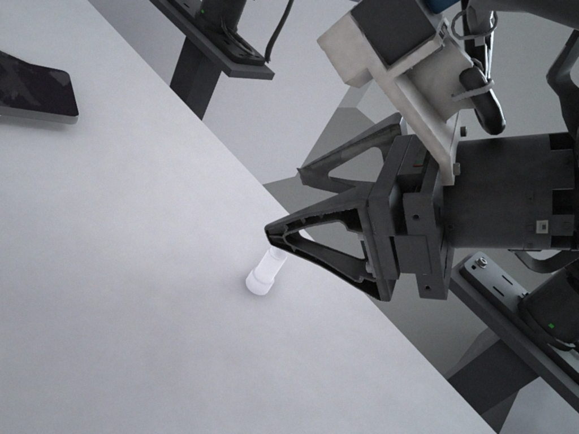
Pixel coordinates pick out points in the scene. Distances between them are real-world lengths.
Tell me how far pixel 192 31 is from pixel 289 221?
1.720 ft

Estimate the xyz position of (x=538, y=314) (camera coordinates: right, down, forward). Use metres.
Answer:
(0.257, 0.101, 0.446)

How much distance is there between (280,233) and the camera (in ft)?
0.831

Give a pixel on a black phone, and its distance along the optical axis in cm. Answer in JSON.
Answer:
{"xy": [29, 81], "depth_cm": 35.9}

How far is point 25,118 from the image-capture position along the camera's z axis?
33.6 cm

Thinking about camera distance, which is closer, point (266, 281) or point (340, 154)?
point (340, 154)

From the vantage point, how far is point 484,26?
17.5 cm

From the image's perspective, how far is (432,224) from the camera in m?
0.189

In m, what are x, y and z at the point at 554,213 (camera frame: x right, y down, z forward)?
(0.117, -0.002, 0.190)

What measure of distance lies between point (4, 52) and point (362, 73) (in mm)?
356

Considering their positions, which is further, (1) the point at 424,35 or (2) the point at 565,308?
(2) the point at 565,308

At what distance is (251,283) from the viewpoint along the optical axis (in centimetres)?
32.4

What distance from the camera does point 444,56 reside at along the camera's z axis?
0.628ft

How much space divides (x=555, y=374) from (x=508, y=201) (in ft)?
1.059

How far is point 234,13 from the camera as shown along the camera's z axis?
0.660m

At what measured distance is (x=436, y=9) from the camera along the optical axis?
0.180 metres

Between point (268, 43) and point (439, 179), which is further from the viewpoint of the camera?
point (268, 43)

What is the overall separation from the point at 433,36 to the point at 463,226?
8.9 centimetres
